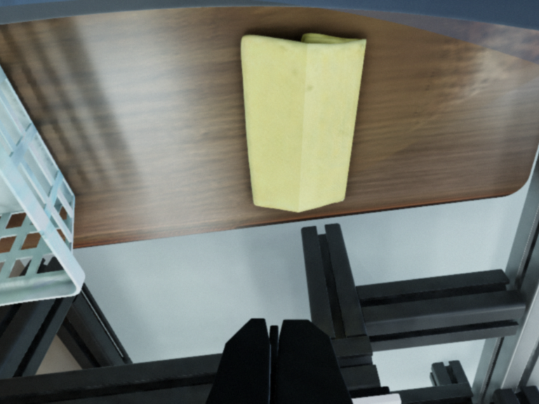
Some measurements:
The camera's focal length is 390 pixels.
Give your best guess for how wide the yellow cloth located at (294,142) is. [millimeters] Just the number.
64
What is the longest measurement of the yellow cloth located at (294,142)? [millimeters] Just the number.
105
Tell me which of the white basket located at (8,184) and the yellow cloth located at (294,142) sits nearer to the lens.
white basket
